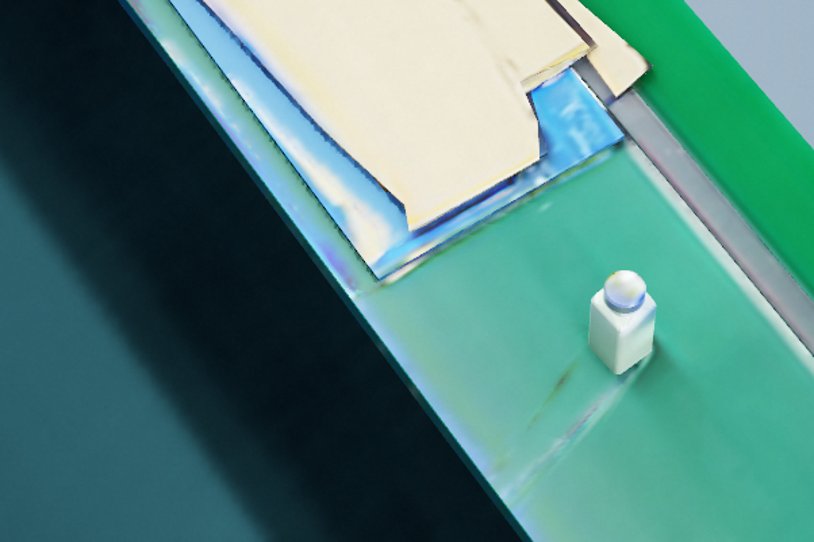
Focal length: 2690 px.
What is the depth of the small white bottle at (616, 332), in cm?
260.5
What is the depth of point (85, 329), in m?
3.559
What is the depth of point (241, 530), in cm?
341.1
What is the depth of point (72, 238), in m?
3.629
